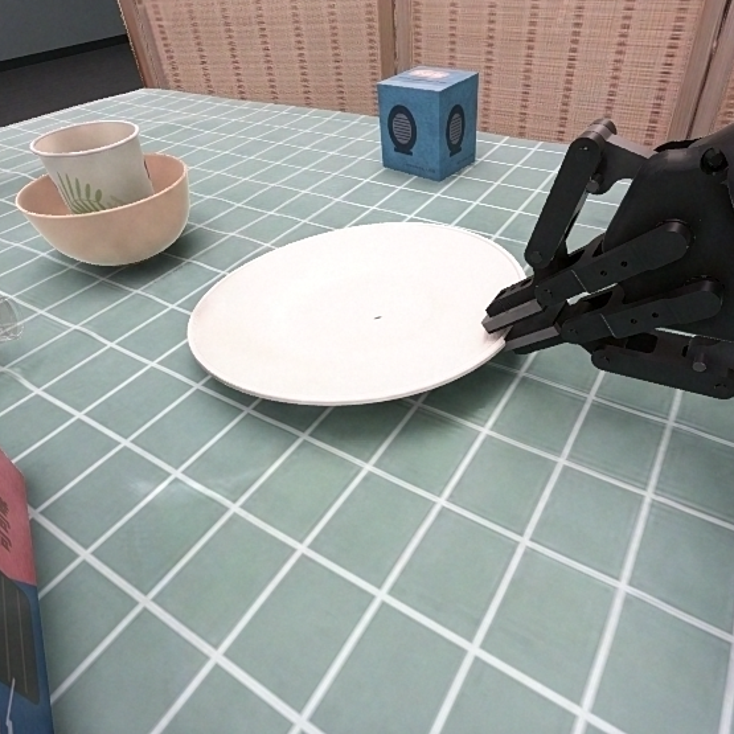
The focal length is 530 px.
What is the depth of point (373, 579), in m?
0.205
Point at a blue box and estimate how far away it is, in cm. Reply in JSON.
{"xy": [417, 146], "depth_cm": 49.1}
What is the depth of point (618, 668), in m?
0.177
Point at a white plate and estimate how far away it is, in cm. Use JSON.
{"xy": [316, 316], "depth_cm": 33.4}
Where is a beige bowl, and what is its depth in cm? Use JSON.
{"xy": [130, 237], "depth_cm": 36.5}
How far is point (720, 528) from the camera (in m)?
0.214
